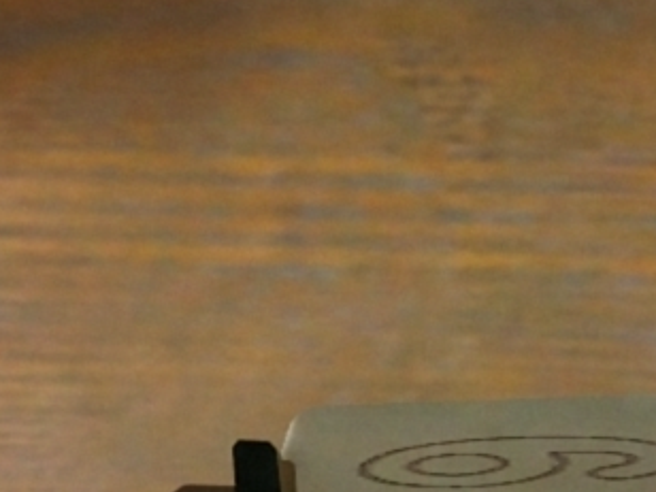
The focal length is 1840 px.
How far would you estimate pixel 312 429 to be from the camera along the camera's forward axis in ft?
0.359

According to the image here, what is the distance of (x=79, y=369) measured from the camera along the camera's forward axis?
17.7cm

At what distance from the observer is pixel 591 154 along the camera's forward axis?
6.67 inches

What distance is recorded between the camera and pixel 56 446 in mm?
178

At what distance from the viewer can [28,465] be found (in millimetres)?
178

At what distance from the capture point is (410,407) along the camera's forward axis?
114 mm

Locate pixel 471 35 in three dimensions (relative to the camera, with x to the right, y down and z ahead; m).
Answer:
(0.013, -0.019, 0.169)

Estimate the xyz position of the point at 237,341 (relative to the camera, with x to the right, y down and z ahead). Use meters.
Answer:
(-0.009, 0.009, 0.175)

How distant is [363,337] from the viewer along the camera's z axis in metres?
0.174

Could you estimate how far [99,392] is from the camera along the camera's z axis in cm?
17.7

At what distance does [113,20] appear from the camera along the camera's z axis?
0.171m
